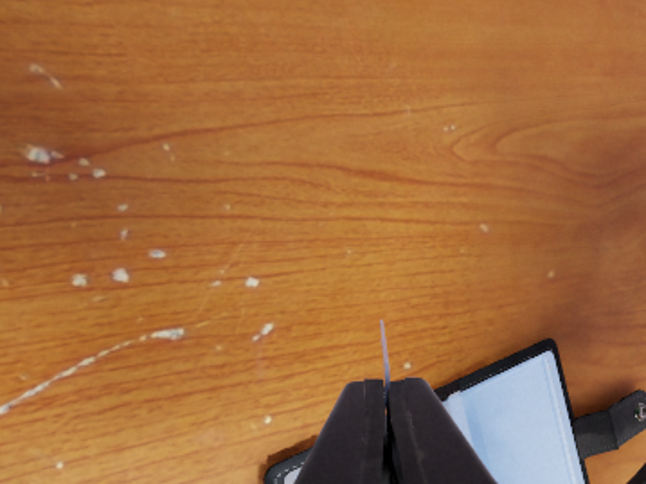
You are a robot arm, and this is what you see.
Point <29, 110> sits 20.3 centimeters from the camera.
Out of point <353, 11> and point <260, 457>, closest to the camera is point <260, 457>.
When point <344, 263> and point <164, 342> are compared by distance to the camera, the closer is point <164, 342>.
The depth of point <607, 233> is 32.7 centimeters.
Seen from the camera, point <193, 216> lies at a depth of 22.3 centimeters.
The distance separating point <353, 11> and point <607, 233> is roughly 17.7 centimeters.
